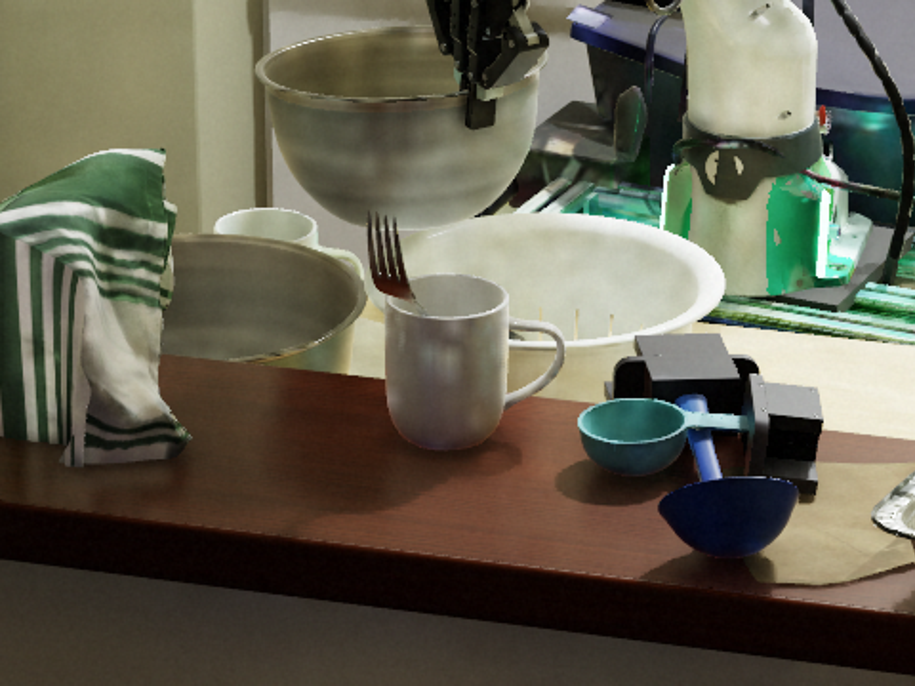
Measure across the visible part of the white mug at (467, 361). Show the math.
Actual size ~ 11.9 cm
Edge pixels: (385, 361), (563, 361)
Apparent size = 563 - 385 = 178 px
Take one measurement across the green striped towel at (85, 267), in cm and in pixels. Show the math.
Actual size ~ 20.8 cm
Edge pixels: (79, 160), (96, 462)
Apparent size = sqrt((96 - 79)**2 + (462 - 160)**2) = 302 px
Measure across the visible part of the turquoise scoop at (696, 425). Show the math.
Actual size ~ 15.8 cm
Edge pixels: (581, 413), (819, 438)
Apparent size = sqrt((819 - 581)**2 + (438 - 413)**2) = 239 px
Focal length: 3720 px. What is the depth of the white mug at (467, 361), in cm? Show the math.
Depth = focal length * actual size / apparent size = 3720 * 11.9 / 178 = 248.7 cm
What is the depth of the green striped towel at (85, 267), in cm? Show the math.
Depth = focal length * actual size / apparent size = 3720 * 20.8 / 302 = 256.2 cm
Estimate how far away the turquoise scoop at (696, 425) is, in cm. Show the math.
Depth = focal length * actual size / apparent size = 3720 * 15.8 / 239 = 245.9 cm
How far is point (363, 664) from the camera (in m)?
2.424
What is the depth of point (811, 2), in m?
3.254
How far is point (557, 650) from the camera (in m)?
2.384
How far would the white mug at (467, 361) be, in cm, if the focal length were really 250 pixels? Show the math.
Depth = focal length * actual size / apparent size = 250 * 11.9 / 178 = 16.7 cm
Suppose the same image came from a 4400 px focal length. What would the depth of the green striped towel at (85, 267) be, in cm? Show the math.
Depth = focal length * actual size / apparent size = 4400 * 20.8 / 302 = 303.0 cm
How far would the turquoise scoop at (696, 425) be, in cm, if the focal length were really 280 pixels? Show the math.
Depth = focal length * actual size / apparent size = 280 * 15.8 / 239 = 18.5 cm
